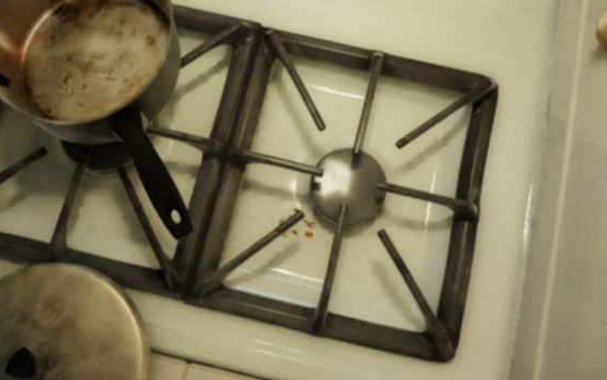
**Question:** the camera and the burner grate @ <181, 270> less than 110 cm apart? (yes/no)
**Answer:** Yes.

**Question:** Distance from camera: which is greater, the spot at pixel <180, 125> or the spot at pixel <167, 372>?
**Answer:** The spot at pixel <180, 125> is deeper.

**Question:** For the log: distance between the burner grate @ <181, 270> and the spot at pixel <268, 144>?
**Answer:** 14.7 cm

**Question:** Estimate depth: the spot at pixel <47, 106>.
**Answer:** 52.9 cm.

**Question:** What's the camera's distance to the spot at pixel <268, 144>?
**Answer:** Estimated at 58.7 cm.

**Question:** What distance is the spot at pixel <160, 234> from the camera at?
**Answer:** The depth is 56.4 cm.

